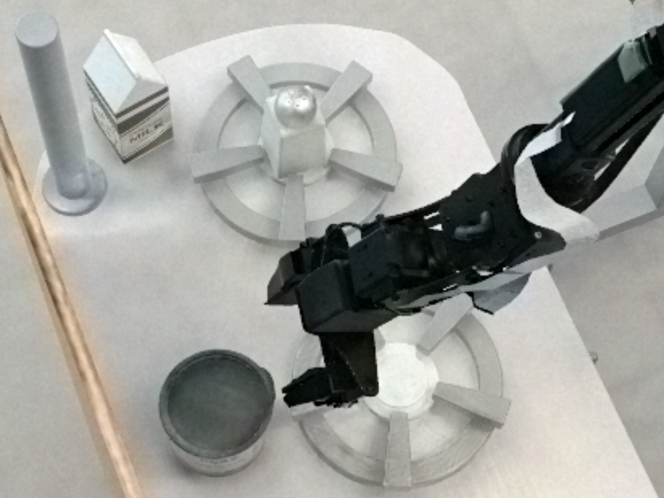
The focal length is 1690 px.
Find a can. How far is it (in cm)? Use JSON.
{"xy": [213, 411], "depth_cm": 97.9}
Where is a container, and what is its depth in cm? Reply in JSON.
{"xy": [294, 152], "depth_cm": 106.4}
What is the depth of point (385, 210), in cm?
110.7
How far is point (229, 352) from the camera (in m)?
0.99
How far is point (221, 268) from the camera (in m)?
1.07
